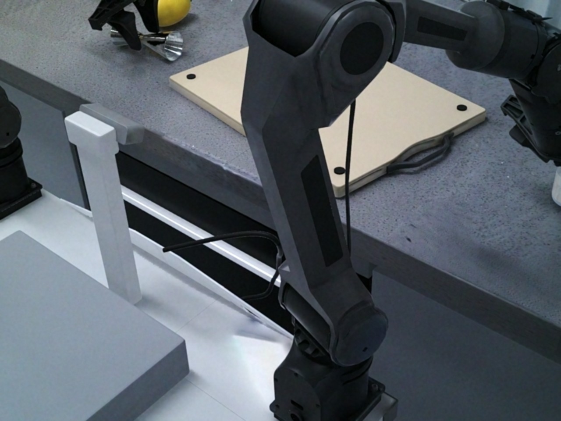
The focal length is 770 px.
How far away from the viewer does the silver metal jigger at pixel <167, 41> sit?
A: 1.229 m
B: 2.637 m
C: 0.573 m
A: 1.229 m
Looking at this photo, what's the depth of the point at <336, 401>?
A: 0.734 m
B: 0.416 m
A: 0.734 m
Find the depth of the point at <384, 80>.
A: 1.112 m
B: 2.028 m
A: 1.112 m
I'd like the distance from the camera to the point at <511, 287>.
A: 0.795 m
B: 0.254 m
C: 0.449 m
A: 0.795 m
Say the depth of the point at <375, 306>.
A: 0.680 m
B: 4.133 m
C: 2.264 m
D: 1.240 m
A: 0.680 m
